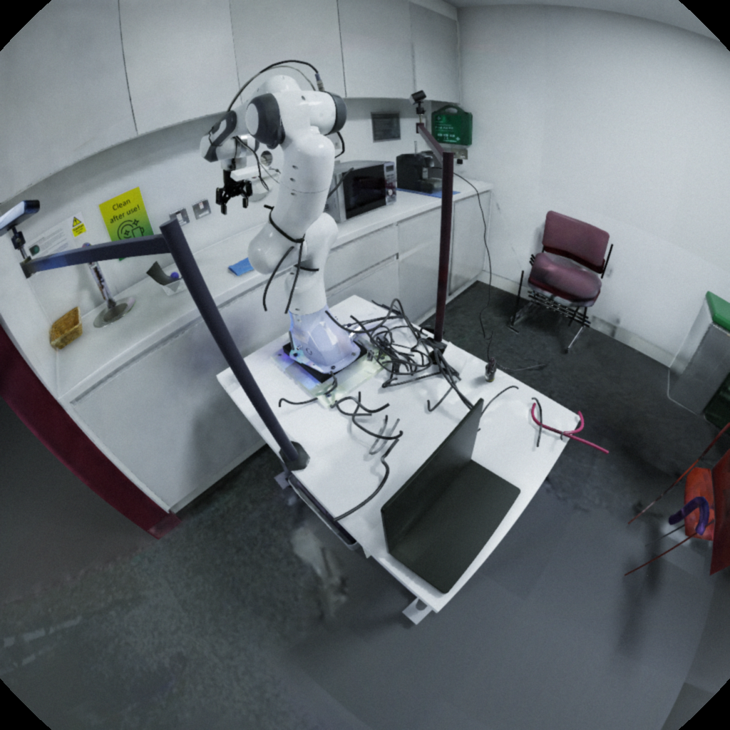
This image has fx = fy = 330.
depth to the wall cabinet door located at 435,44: 145 centimeters.
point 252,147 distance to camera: 80 centimeters.
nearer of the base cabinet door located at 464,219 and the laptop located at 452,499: The laptop.
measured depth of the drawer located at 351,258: 149 centimeters.
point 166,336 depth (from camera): 100 centimeters.
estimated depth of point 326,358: 90 centimeters.
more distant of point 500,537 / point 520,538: Point 520,538.
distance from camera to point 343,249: 143 centimeters.
